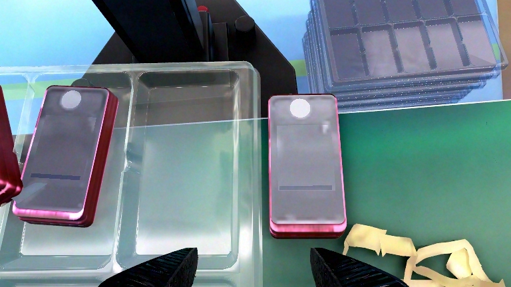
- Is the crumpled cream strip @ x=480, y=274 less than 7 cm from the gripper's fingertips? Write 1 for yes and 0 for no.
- 0
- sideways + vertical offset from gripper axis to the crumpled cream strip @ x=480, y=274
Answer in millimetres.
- 154 mm to the right, 35 mm down.
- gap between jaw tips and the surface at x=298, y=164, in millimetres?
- 73 mm.
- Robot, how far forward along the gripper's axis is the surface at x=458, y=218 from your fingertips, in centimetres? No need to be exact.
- 5 cm.
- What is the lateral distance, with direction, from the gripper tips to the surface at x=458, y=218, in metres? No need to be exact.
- 0.15 m to the right.
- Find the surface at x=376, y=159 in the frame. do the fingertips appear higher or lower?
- Lower.
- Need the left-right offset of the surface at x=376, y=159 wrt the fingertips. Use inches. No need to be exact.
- 4 in to the right.
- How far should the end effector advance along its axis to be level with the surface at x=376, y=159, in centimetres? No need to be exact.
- 7 cm.
